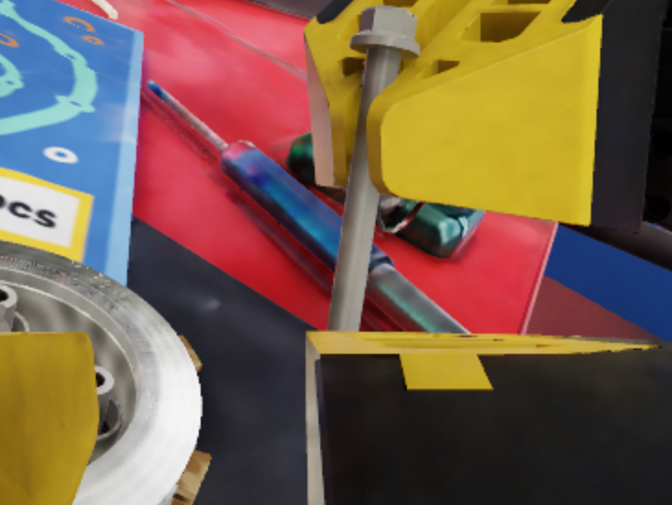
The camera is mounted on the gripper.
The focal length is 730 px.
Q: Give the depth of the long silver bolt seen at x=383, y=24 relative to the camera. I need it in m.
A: 0.115 m
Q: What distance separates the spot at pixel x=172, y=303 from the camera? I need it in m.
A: 0.272 m
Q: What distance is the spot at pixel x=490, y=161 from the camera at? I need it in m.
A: 0.118 m
